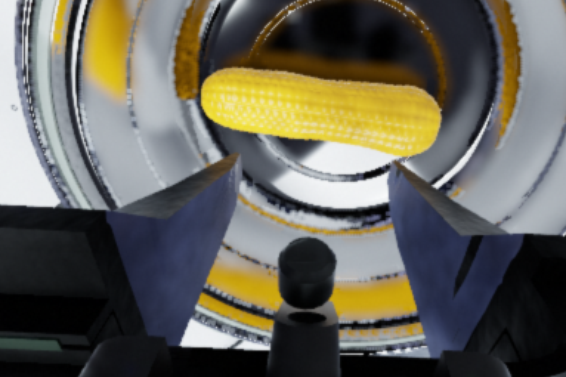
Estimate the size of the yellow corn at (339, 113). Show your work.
Actual size ≈ 12.7 cm
Opposite edges: (201, 97), (440, 125)
Apparent size = √((440 − 201)² + (125 − 97)²) = 241 px
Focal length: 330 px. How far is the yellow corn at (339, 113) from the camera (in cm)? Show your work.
Distance = focal length × actual size ÷ apparent size = 330 × 12.7 ÷ 241 = 17.4 cm
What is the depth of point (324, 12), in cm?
18.1
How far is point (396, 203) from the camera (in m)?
0.126
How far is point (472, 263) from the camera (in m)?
0.082
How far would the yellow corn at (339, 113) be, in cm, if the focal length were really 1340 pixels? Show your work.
Distance = focal length × actual size ÷ apparent size = 1340 × 12.7 ÷ 241 = 70.6 cm
